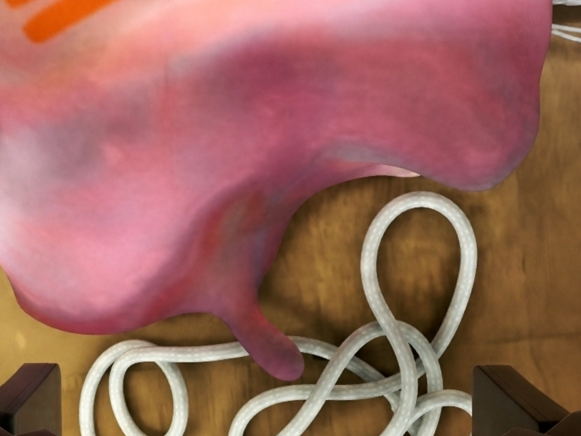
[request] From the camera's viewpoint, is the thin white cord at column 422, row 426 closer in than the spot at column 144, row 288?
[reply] No.
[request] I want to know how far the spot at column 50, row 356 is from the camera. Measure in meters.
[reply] 0.317
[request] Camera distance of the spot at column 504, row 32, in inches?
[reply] 8.5
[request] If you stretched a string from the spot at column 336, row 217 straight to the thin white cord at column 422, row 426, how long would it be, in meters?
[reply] 0.084
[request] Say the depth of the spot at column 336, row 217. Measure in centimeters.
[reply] 29.9
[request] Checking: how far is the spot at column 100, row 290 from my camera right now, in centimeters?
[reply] 24.8
